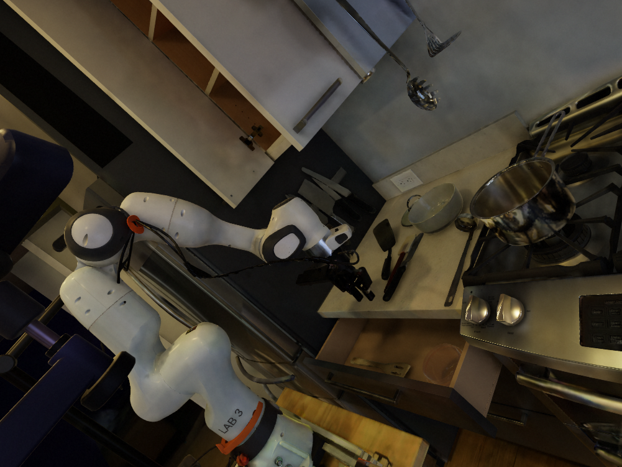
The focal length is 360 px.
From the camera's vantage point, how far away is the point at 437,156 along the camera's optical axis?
1320 mm

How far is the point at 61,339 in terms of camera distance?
0.222 metres

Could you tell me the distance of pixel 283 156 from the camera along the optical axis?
144.5 cm

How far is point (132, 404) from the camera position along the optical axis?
74.0 cm

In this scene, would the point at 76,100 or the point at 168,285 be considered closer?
the point at 76,100

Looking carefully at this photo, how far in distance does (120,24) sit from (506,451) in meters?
2.109

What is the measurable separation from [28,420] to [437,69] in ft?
4.010

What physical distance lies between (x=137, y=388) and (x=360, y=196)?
115.0cm

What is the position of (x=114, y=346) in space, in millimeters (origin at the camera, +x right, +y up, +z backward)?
(-388, -223, -701)

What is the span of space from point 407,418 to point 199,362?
44.78 inches

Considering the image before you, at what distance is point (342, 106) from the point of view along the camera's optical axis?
141.1cm

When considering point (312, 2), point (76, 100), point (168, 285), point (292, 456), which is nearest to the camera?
point (292, 456)

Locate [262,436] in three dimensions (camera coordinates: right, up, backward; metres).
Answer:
(-0.103, -0.431, -0.757)

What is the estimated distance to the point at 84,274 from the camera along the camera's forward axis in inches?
27.74

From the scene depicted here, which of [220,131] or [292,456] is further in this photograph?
[220,131]

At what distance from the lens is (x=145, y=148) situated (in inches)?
47.25

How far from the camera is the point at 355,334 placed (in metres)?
1.389
